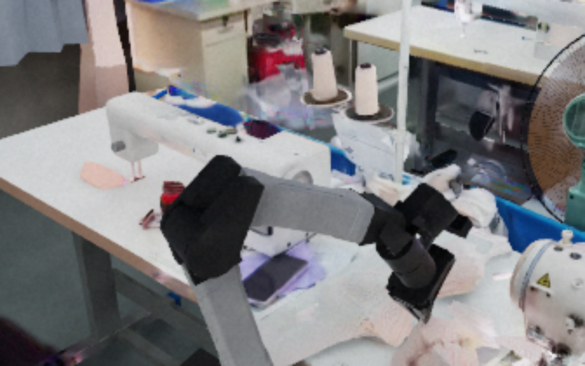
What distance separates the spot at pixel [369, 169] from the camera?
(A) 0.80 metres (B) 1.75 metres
B

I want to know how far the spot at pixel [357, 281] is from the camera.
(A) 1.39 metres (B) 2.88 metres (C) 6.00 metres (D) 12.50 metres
A

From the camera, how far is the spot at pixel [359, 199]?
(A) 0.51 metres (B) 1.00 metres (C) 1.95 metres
B

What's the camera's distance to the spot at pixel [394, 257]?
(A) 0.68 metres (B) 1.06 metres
B

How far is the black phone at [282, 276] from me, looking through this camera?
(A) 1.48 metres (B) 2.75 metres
A

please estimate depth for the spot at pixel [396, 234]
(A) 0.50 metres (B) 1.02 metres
B

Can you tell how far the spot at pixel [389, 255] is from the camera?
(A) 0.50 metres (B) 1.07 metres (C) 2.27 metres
B

